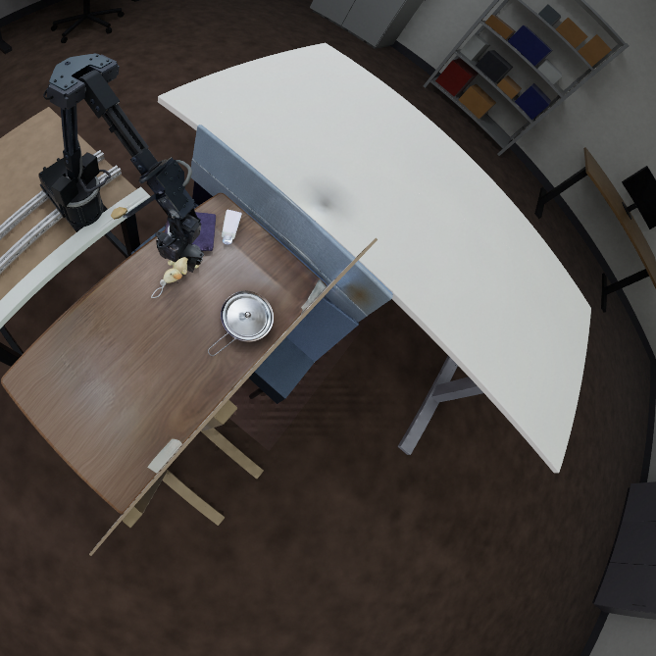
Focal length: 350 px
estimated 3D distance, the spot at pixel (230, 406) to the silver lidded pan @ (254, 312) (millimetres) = 239
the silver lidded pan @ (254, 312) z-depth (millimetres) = 684
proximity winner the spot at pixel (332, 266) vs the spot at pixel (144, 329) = spot at pixel (144, 329)
